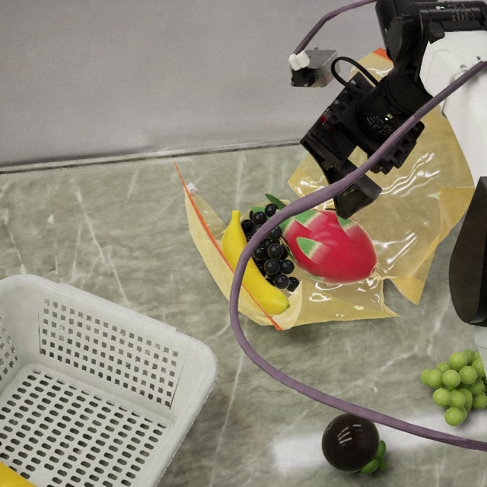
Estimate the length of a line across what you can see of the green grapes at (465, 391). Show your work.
Real span ≈ 5.9 cm
Edge pixels: (448, 363), (475, 407)
Span in the image = √((475 − 448)² + (407 − 363)²) = 52 px
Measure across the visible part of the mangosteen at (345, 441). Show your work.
Real span ≈ 6.6 cm
Edge pixels: (321, 439), (386, 447)
Span in the image = √((386 − 321)² + (447 − 439)²) = 65 px
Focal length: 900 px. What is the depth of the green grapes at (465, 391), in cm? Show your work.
Distance from the camera = focal length × real span / span in the image = 900 × 5.9 / 52 = 102.1 cm
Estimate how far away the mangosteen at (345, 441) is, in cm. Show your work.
Distance from the camera = focal length × real span / span in the image = 900 × 6.6 / 65 = 91.4 cm
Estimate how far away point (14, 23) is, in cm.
112.3
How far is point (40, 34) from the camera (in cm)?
114.1
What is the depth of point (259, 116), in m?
1.302
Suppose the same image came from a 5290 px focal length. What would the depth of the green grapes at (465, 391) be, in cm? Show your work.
Distance from the camera = focal length × real span / span in the image = 5290 × 5.9 / 52 = 600.2 cm
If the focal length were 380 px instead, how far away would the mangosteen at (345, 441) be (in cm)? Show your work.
Distance from the camera = focal length × real span / span in the image = 380 × 6.6 / 65 = 38.6 cm
